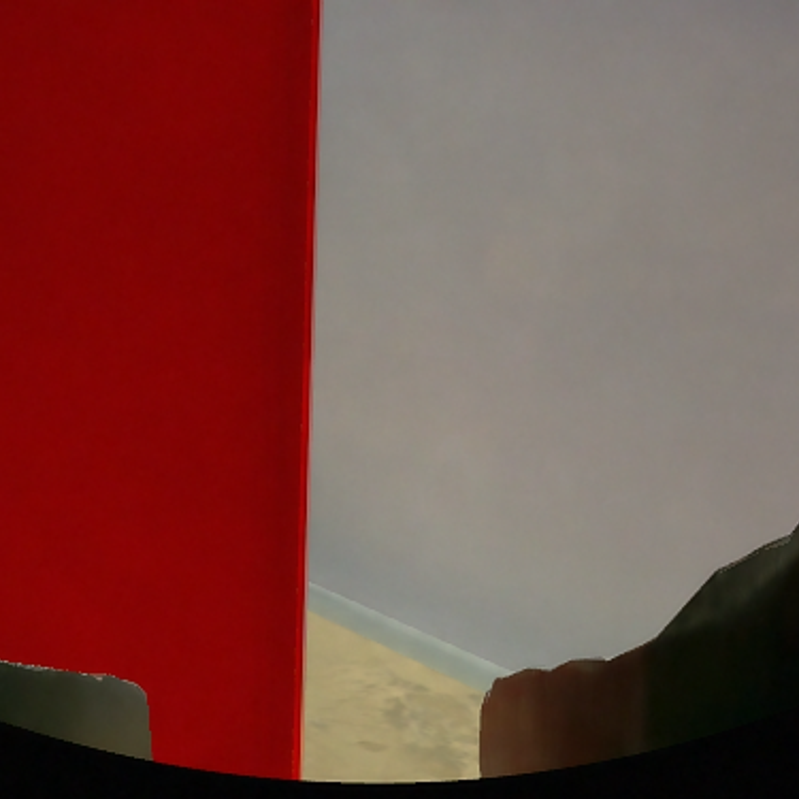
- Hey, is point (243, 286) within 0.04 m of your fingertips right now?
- No
